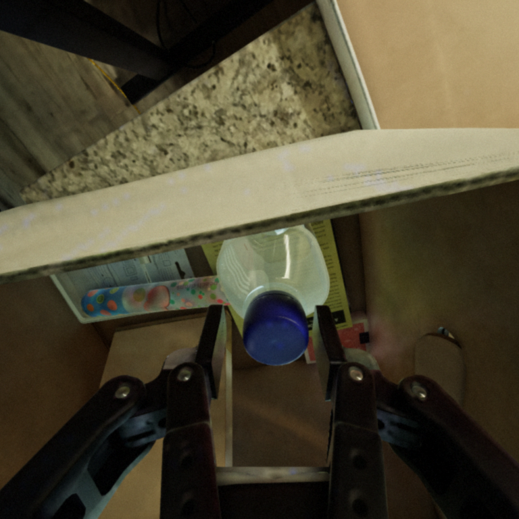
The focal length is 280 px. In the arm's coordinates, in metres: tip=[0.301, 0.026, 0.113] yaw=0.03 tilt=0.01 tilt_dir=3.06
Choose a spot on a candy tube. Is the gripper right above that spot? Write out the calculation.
Candy tube: pixel (107, 301)
Going straight down, the gripper lands at: (269, 219)
Gap right in the picture ≈ -0.183 m
Gap up in the picture ≈ -0.095 m
Picture right, in the arm's axes = (cos(yaw), sin(yaw)) = (cos(0.03), sin(0.03)) = (1.000, 0.030)
Picture up, in the arm's axes = (-sin(yaw), cos(yaw)) = (-0.030, 1.000)
Move = gap right × picture right + gap up × picture up = -0.183 × (1.000, 0.030) + (-0.095) × (-0.030, 1.000) = (-0.180, -0.100) m
Goal = tip + move = (0.301, 0.026) + (-0.180, -0.100) = (0.121, -0.074) m
Distance to move = √((-0.180)² + (-0.100)²) = 0.206 m
Lined up (within 0.02 m)? 0.206 ≥ 0.02, so no
